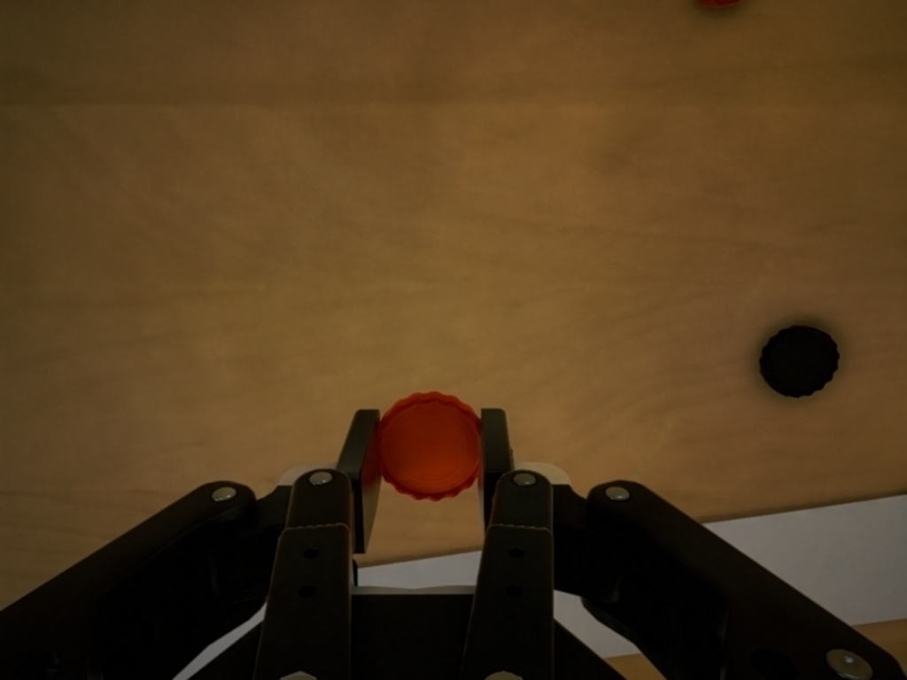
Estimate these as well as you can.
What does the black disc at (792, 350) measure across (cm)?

3

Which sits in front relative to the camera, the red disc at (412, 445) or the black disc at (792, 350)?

red disc

